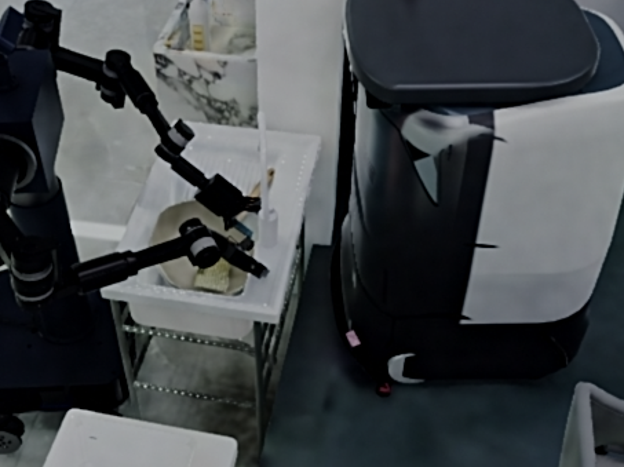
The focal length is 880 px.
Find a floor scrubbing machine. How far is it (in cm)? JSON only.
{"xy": [459, 236], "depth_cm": 218.2}
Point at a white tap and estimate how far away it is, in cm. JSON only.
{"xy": [270, 218], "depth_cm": 229.0}
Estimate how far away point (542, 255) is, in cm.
223.9
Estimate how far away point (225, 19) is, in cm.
331.7
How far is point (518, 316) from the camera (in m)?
2.39
